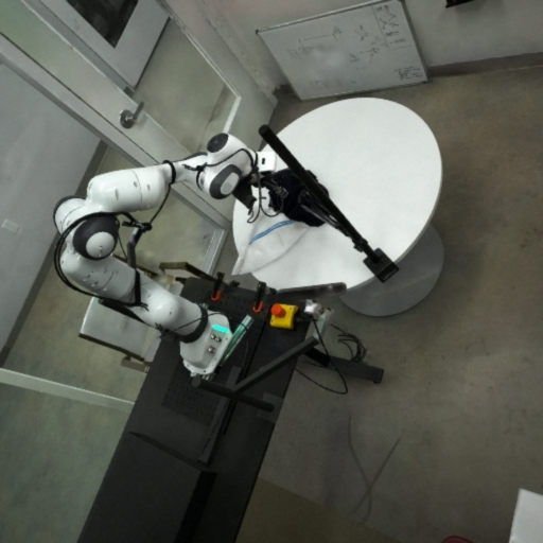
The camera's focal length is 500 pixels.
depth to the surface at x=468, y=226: 7.8 ft
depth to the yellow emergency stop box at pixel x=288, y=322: 5.2 ft
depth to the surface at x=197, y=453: 5.4 ft
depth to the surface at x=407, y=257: 8.1 ft
